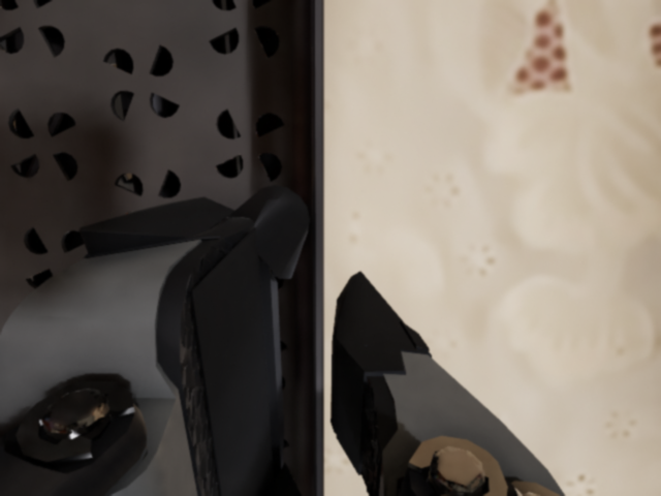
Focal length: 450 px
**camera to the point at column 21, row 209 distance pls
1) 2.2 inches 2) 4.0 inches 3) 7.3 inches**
2

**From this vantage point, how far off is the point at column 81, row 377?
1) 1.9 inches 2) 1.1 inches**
1

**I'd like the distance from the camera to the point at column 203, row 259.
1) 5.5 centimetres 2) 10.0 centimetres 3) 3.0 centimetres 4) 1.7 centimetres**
1

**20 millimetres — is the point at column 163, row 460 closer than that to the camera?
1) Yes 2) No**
2

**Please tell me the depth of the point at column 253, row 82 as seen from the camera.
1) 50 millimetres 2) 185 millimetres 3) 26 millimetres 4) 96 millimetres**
4

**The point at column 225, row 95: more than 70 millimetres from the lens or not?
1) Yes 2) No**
1

